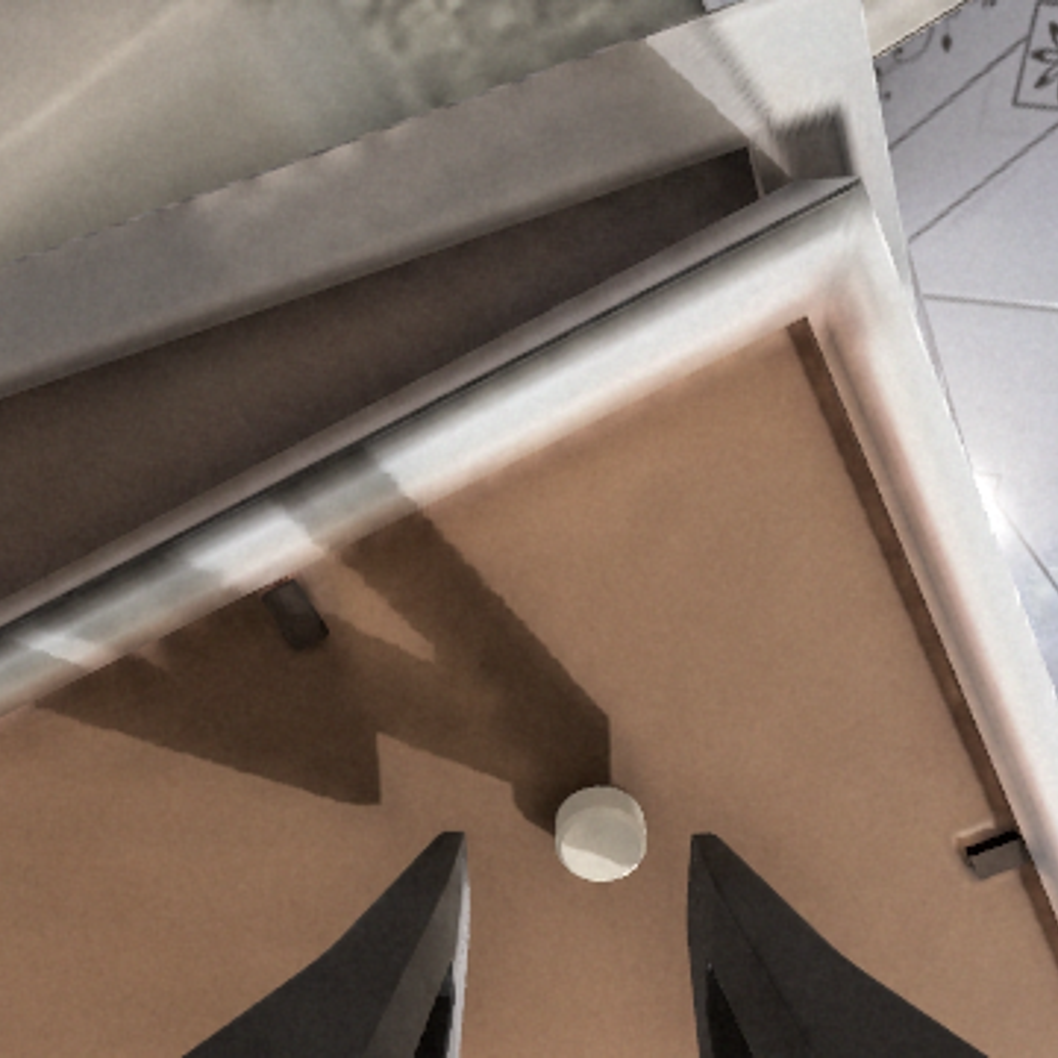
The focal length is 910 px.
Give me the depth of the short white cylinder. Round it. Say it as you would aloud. Four inches
